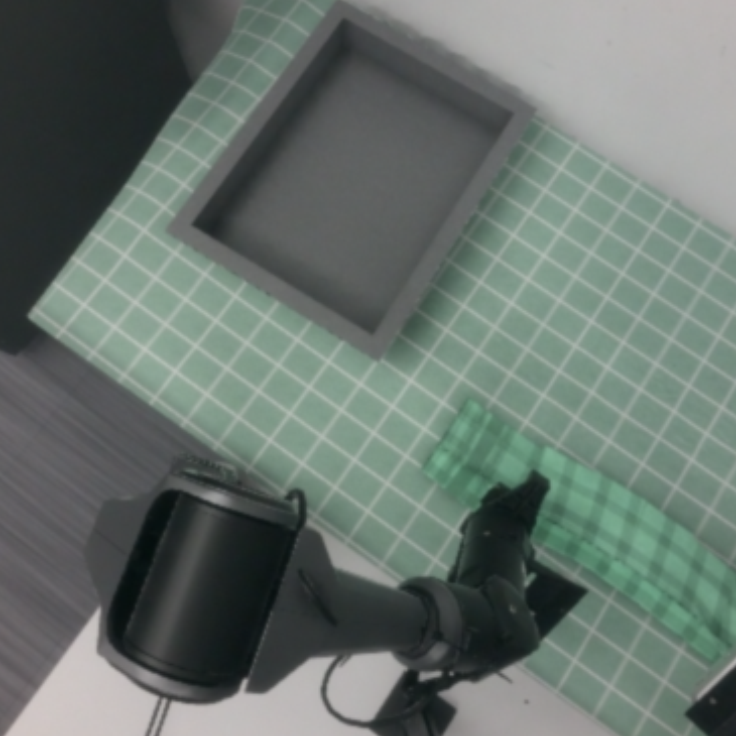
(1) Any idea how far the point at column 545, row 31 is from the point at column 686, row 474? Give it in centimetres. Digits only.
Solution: 54.9
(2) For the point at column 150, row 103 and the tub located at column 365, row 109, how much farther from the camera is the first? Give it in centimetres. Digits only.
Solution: 49.8
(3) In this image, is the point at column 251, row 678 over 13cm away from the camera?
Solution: yes
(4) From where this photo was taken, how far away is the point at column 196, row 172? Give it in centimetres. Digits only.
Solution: 82.6
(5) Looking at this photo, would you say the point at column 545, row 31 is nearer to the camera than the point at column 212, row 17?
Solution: yes
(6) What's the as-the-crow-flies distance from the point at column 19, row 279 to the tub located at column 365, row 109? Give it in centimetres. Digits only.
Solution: 86.9
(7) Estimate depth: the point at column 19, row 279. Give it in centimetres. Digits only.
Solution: 131.8
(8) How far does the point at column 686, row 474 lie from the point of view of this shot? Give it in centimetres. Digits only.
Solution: 77.1
